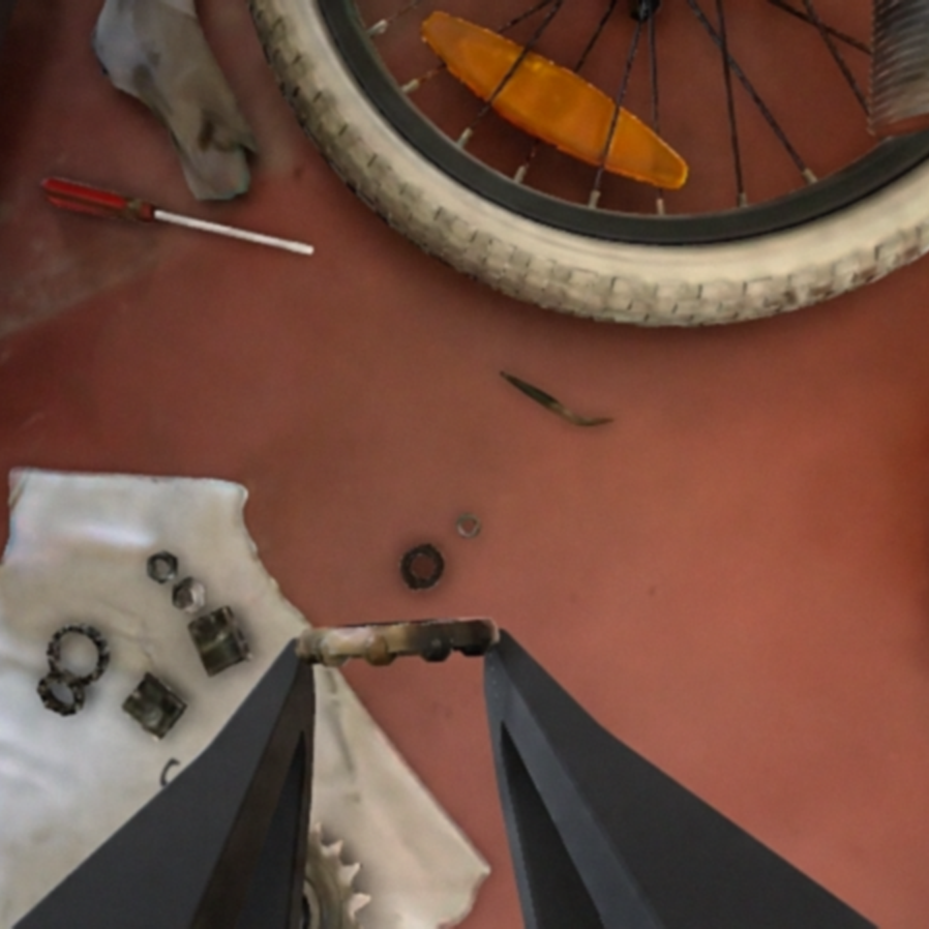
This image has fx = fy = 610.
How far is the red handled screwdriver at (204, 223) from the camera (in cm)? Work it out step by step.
Real span ≈ 13.8 cm
Edges: (38, 187), (313, 248)
Apparent span = √((313 − 38)² + (248 − 187)²) = 282 px
Distance from the camera = focal length × real span / apparent span = 610 × 13.8 / 282 = 29.9 cm
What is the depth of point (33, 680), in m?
0.317
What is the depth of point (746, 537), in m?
0.295
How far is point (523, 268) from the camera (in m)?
0.252
